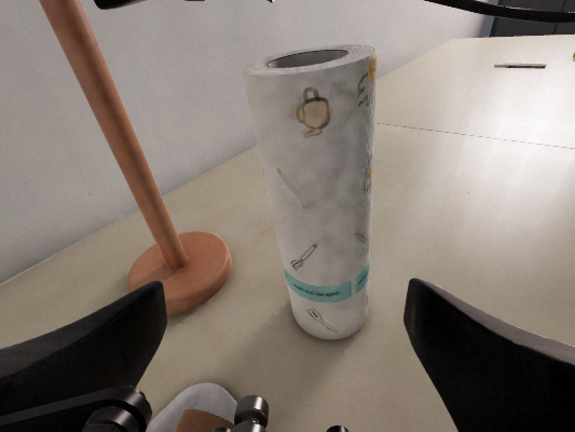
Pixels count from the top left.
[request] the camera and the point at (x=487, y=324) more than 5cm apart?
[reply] yes
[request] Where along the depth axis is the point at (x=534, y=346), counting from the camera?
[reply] 6.7cm
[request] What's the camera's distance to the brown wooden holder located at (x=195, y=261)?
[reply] 37.2cm
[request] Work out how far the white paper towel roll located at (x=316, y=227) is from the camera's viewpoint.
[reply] 20.5cm
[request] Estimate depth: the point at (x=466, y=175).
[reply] 50.0cm
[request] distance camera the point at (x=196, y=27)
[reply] 51.3cm
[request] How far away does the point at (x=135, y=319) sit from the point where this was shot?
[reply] 9.6cm
